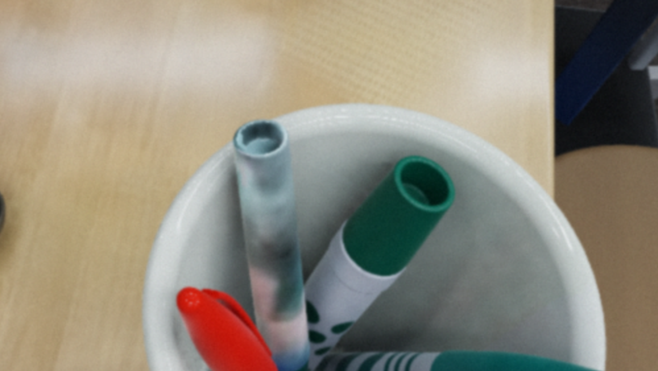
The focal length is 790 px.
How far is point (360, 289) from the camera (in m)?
0.190
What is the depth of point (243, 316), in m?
0.160
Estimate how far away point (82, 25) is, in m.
0.340
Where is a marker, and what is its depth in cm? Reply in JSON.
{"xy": [281, 321], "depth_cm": 19.2}
